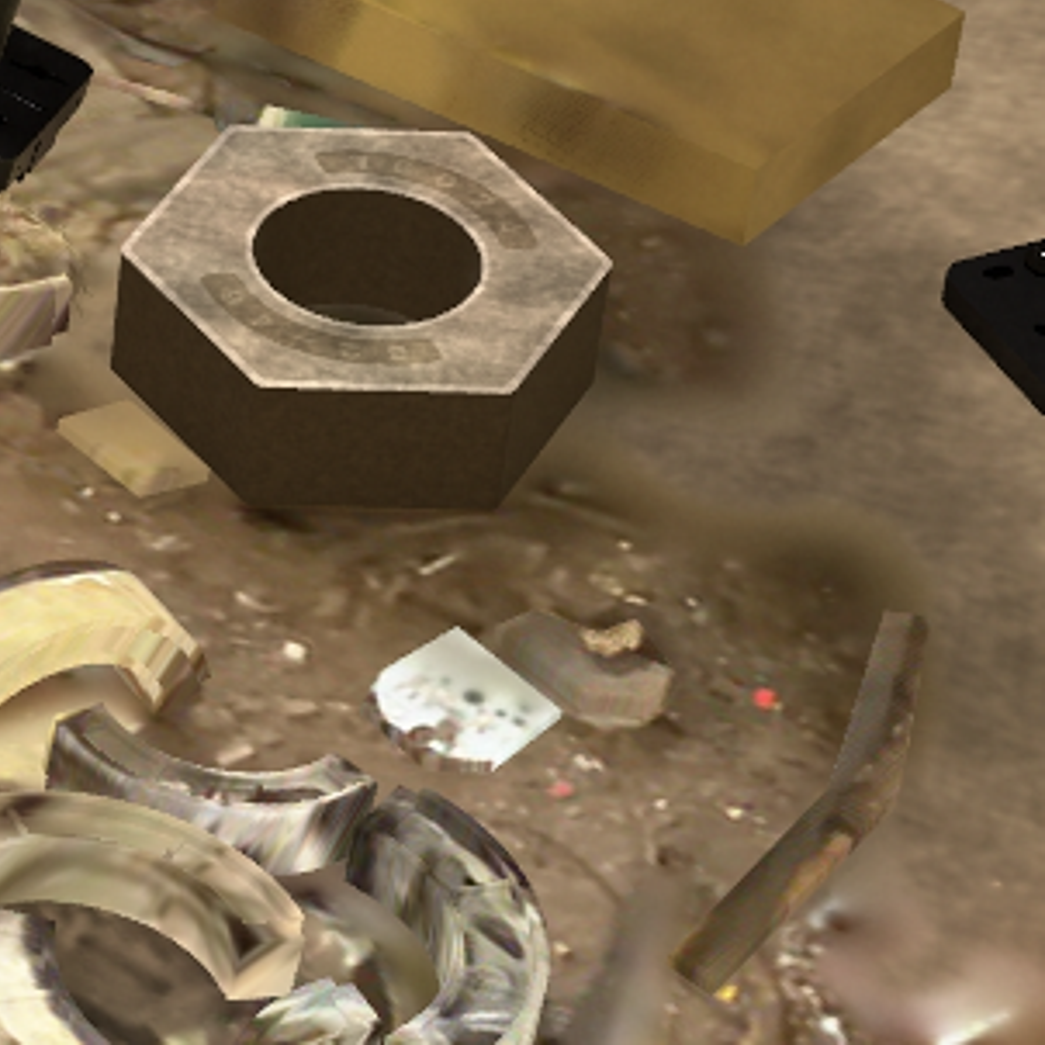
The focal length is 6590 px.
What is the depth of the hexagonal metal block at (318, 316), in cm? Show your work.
True span ≈ 14.7 cm
Endpoints: (114, 309), (601, 326)
Span in pixels = √((601 − 114)² + (326 − 309)²) = 487 px
Depth = focal length × true span / span in pixels = 6590 × 14.7 / 487 = 198.9 cm
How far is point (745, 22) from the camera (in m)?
2.12
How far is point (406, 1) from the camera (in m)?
2.12
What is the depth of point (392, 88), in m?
2.13
